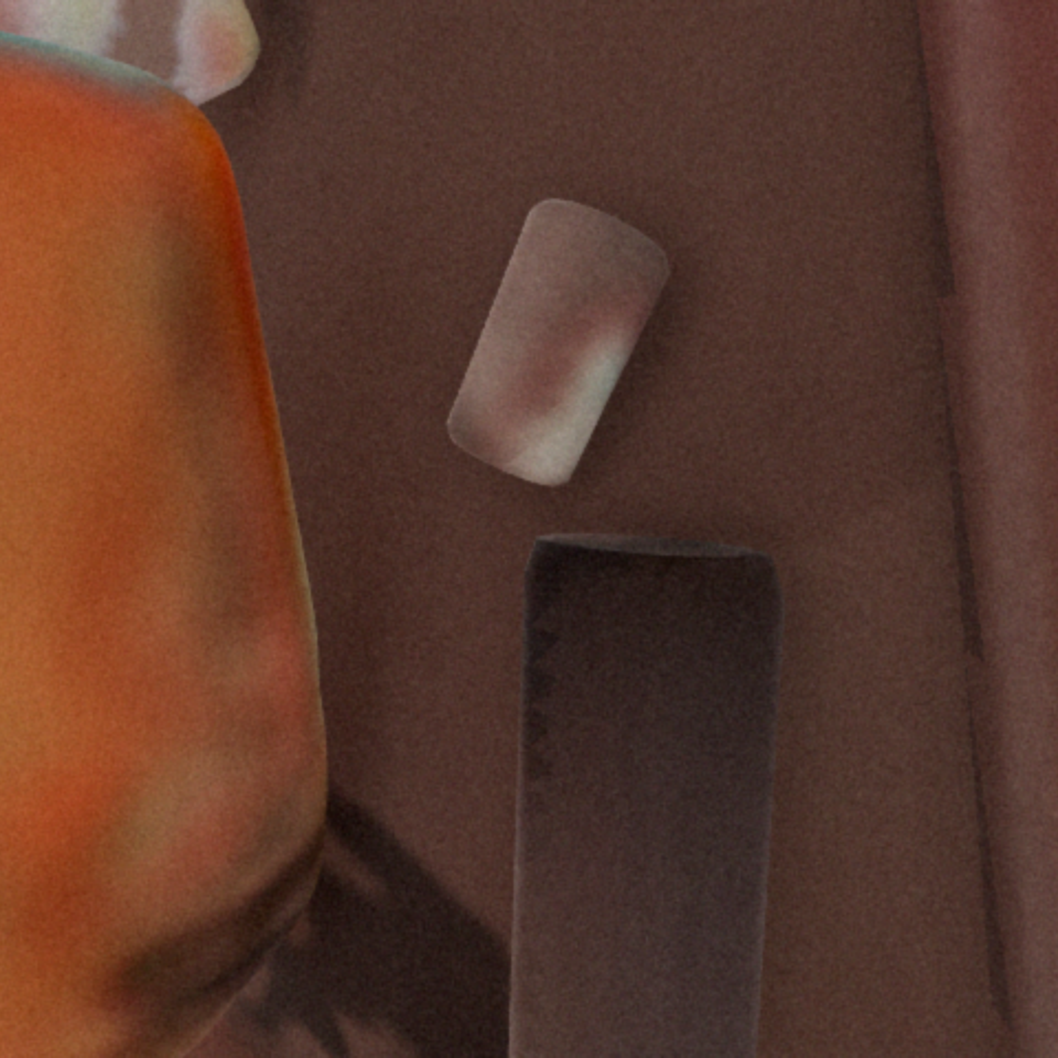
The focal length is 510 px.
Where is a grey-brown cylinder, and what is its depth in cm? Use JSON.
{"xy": [653, 807], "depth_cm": 5.8}
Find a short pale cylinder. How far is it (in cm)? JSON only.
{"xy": [576, 355], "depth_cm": 7.5}
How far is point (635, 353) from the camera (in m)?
0.090
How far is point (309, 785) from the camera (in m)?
0.113
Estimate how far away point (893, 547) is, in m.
0.070
